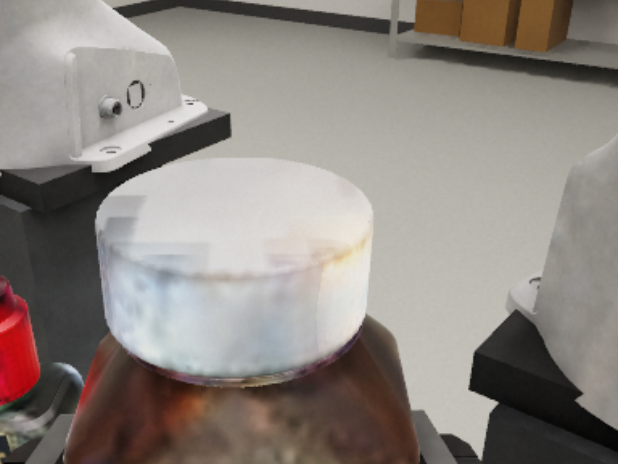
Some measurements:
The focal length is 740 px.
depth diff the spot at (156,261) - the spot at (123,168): -18.9 in
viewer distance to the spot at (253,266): 3.8 in
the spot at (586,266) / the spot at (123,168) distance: 14.6 in
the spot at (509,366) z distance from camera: 13.2 in
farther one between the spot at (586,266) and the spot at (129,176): the spot at (129,176)
